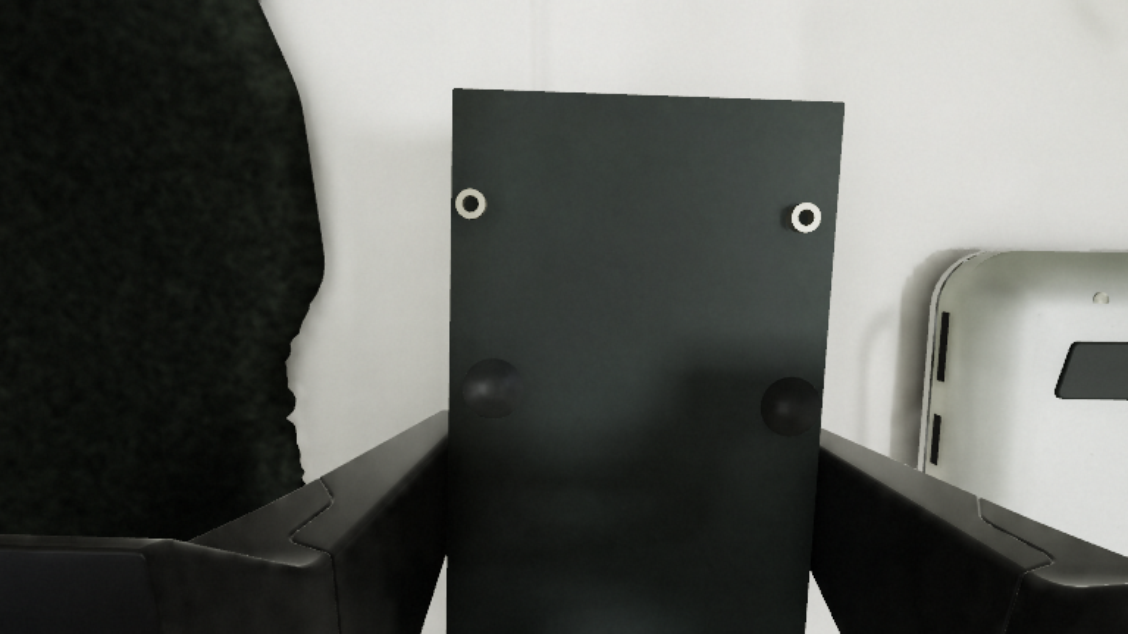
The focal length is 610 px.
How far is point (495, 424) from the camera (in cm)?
9.2
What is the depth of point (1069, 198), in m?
0.141
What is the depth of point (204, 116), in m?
0.132
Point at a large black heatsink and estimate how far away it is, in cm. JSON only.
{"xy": [658, 213], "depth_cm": 8.9}
